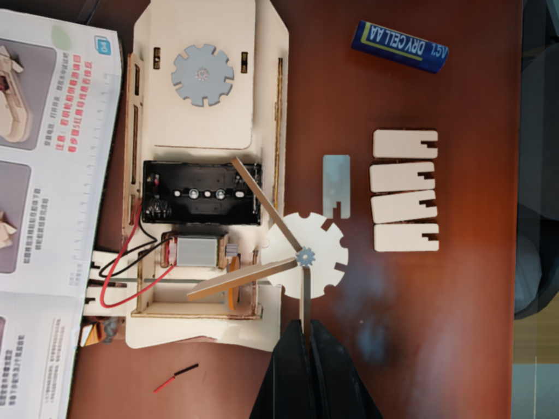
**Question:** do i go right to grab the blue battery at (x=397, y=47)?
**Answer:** yes

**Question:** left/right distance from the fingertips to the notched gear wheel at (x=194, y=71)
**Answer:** left 4.7 cm

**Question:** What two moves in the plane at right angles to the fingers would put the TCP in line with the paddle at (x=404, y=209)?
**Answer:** right 6.1 cm, up 0.6 cm

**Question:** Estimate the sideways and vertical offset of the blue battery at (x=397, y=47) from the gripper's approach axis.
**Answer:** right 5.3 cm, up 8.5 cm

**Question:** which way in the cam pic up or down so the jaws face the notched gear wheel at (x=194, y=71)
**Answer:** up

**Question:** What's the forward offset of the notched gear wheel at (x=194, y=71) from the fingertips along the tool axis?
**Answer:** about 7.8 cm

